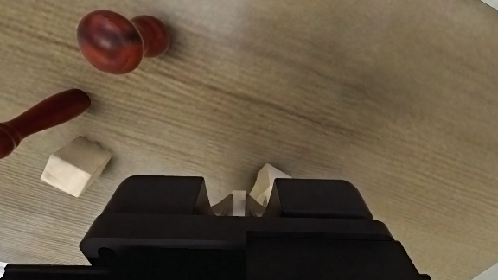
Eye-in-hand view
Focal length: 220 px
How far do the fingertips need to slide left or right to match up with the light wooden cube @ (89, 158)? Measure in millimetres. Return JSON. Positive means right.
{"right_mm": -115}
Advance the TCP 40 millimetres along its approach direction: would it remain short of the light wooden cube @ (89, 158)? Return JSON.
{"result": false}
